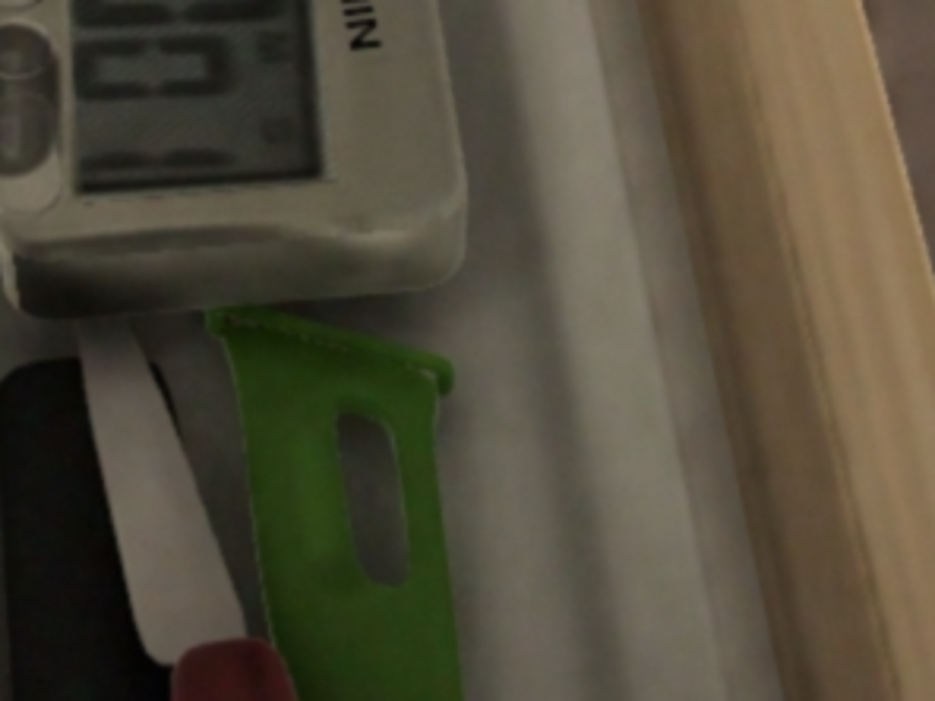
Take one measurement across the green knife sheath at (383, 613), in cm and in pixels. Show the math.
Actual span: about 2.4 cm
Edges: (271, 637), (454, 599)
Span in the image = sqrt((454 - 271)^2 + (637 - 599)^2) = 187 px
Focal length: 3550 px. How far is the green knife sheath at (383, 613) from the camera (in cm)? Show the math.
Depth = focal length * actual span / span in the image = 3550 * 2.4 / 187 = 45.6 cm
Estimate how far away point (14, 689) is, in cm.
45.1
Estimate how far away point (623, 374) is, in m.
0.445
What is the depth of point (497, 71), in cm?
51.4
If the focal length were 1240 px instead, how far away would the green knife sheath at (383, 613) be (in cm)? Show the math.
Depth = focal length * actual span / span in the image = 1240 * 2.4 / 187 = 15.9 cm
